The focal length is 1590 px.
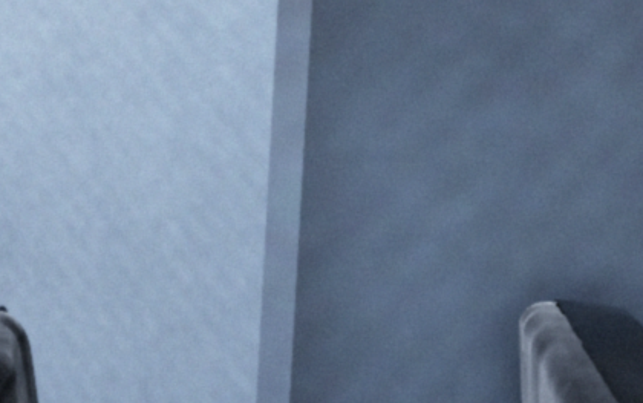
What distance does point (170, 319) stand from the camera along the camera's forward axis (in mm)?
200

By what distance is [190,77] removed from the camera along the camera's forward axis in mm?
193

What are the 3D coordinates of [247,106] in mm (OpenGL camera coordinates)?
(-9, 11, -188)

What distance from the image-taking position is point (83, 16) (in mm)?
203

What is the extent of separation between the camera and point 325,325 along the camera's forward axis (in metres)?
0.091

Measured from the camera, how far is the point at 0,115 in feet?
0.703

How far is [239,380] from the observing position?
0.194m

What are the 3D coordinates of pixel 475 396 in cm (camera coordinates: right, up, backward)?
(0.9, -1.2, -9.6)

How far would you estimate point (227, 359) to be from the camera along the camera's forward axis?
0.640 feet

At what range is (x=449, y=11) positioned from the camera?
0.296 feet

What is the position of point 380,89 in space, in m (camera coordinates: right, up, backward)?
(0.003, 0.006, -0.089)

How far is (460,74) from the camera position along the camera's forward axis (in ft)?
0.299
